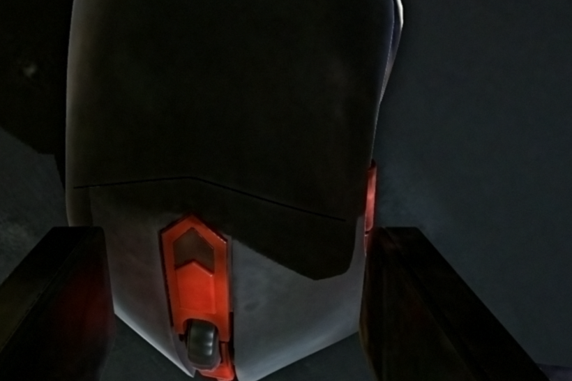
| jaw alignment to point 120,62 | left: 2cm, up: 3cm |
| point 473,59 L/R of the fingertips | right |
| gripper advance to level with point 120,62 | 1cm |
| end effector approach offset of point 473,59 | 3cm |
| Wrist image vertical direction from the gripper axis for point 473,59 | up |
